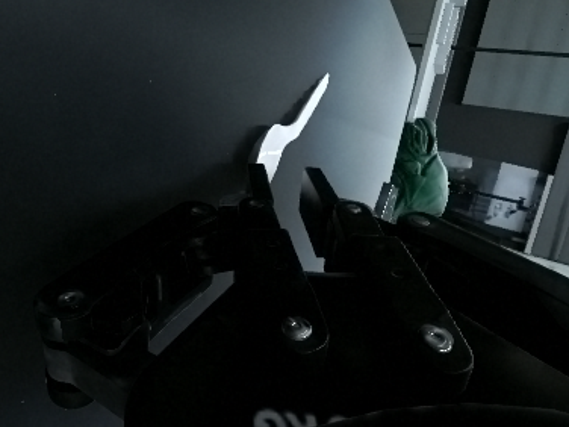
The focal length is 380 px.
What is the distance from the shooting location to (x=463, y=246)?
0.117 m

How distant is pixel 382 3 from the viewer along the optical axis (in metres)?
0.387

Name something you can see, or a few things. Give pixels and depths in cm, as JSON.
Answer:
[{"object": "white spoon", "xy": [273, 140], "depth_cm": 20.6}]

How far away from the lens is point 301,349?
0.229 feet

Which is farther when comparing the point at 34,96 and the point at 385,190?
the point at 385,190

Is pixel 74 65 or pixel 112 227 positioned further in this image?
pixel 112 227

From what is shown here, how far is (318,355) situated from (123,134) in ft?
0.259

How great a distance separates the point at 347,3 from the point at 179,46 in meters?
0.206

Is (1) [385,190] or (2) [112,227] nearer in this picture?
(2) [112,227]

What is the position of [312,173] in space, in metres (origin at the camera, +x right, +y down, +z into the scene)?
(0.010, -0.018, 0.161)

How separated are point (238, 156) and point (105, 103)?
0.091 metres

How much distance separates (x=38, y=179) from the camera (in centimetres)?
8.3

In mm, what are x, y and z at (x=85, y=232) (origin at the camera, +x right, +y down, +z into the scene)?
(-58, 5, 103)

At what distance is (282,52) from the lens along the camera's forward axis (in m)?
0.195

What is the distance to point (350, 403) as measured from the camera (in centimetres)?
7.1

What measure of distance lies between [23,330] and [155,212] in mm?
54

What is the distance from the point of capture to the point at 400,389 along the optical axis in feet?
0.246

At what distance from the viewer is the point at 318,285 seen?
95mm
